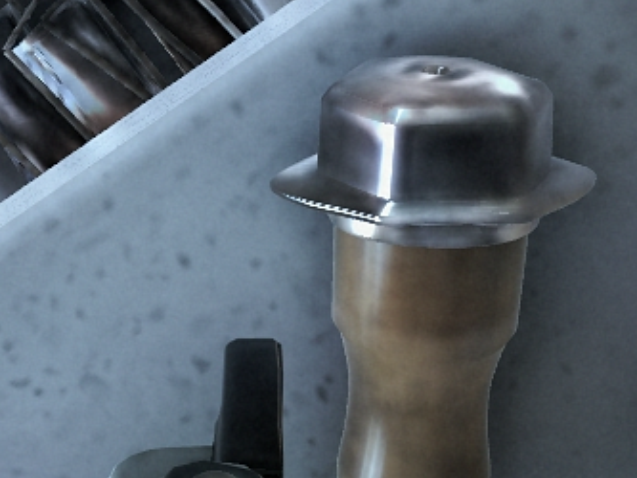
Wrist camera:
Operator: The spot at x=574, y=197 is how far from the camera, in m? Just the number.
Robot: 0.175
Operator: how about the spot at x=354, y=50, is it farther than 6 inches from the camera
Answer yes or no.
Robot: Yes
